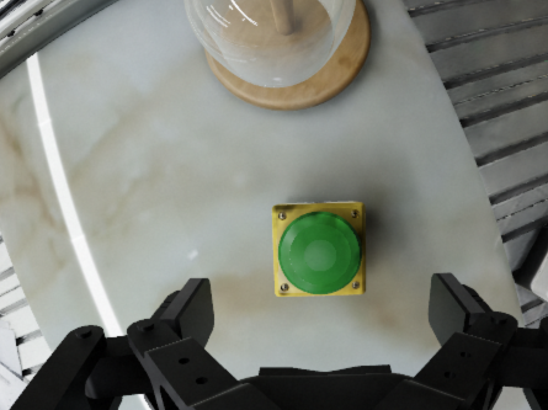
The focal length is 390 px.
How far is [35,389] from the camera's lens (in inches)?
2.91

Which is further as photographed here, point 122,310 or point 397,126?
point 122,310

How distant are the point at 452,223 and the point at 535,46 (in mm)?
215

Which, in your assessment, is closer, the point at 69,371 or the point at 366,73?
the point at 69,371

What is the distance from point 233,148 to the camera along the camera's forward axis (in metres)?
0.361

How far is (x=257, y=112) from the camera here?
357mm

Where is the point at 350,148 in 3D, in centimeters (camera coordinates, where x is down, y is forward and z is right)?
(-5.2, 35.0, 6.9)

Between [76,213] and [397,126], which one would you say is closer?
[397,126]

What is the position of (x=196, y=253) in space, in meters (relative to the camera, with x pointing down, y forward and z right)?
(0.045, 0.368, -0.074)

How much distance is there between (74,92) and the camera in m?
0.376

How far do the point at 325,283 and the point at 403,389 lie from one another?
0.209 m

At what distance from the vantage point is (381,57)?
1.129 feet

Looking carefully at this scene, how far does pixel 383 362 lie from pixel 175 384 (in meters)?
0.331

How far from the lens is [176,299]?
126mm

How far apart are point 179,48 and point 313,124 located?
154 mm

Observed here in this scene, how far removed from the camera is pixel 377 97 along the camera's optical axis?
346 millimetres

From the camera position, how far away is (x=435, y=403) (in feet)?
0.186
